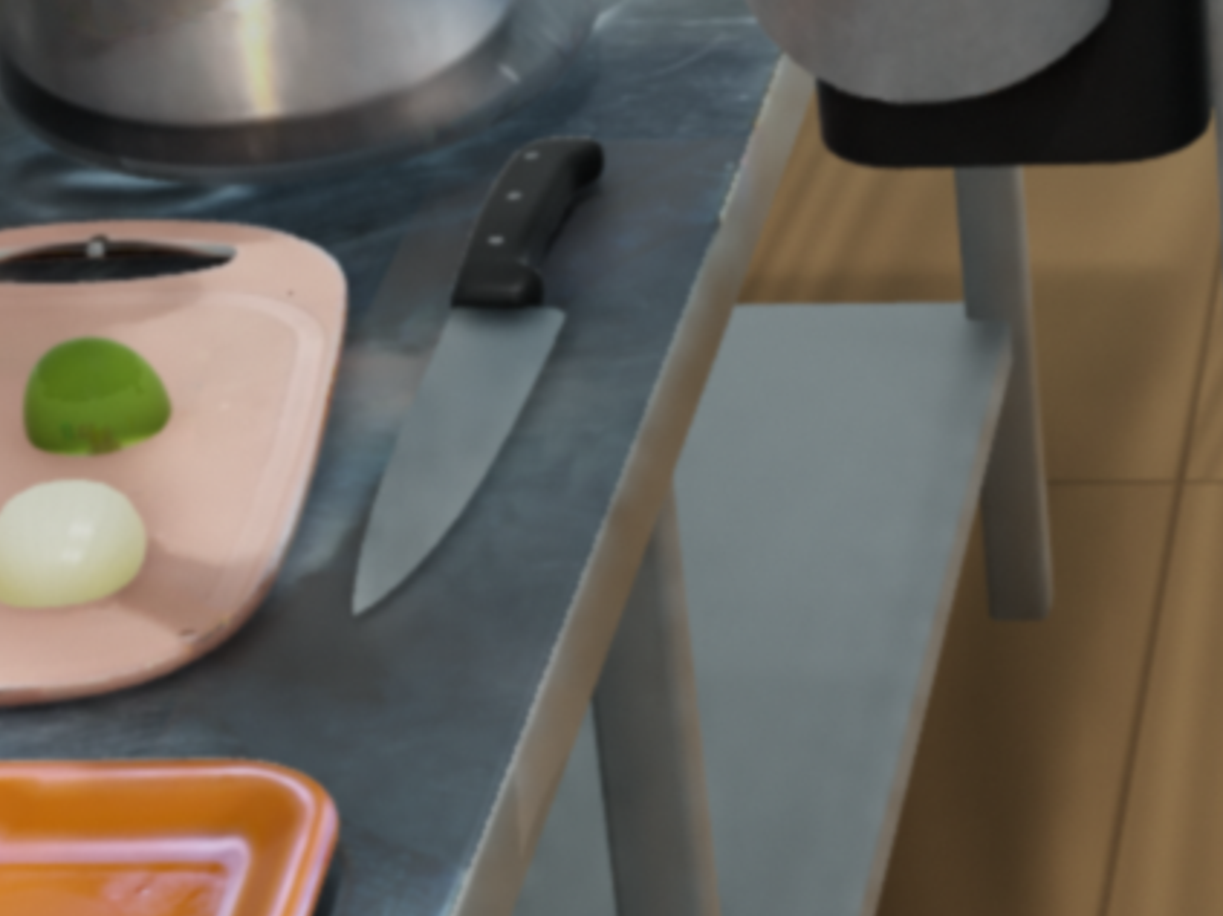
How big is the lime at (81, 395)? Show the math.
Physical size ~ 5.1 cm
Edges: (23, 395), (170, 395)
Size in the image = 170 - 23 = 147 px
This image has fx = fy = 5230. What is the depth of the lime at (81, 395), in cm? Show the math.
Depth = focal length * physical size / size in the image = 5230 * 5.1 / 147 = 181.4 cm
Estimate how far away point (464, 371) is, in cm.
180.9
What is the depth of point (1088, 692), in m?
3.232
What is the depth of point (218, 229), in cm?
194.1
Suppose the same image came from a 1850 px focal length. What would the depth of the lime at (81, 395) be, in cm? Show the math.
Depth = focal length * physical size / size in the image = 1850 * 5.1 / 147 = 64.2 cm
